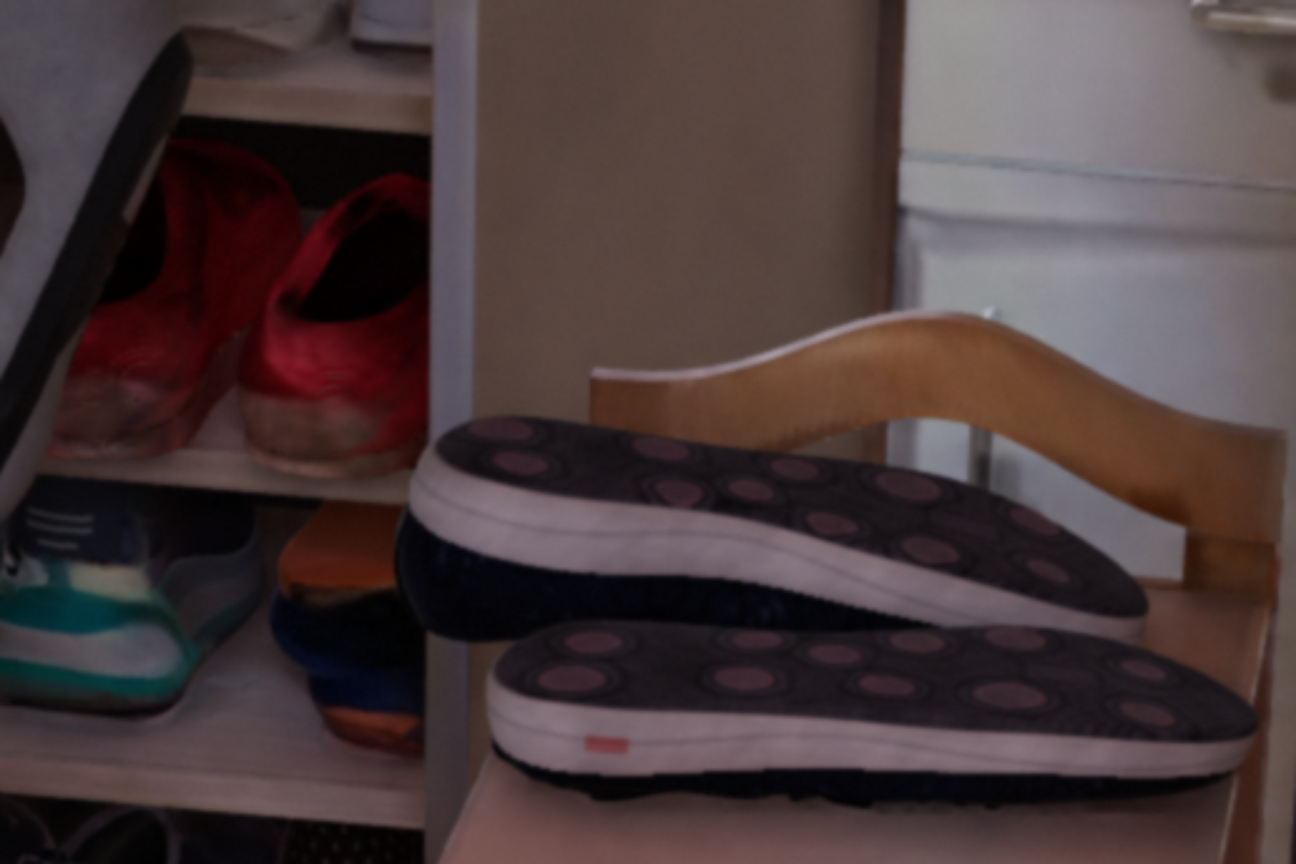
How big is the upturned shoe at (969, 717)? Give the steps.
Real size ≈ 25.7 cm
Edges: (487, 711), (1258, 721)
Size in pixels = √((1258 − 487)² + (721 − 711)²) = 771 px
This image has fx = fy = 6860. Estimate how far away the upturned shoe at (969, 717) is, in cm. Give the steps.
Depth = focal length × real size ÷ size in pixels = 6860 × 25.7 ÷ 771 = 228.7 cm
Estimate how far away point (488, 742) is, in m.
2.581
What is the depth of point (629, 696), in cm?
223.5
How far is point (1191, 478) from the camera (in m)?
2.465
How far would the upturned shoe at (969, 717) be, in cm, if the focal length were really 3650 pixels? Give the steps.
Depth = focal length × real size ÷ size in pixels = 3650 × 25.7 ÷ 771 = 121.7 cm
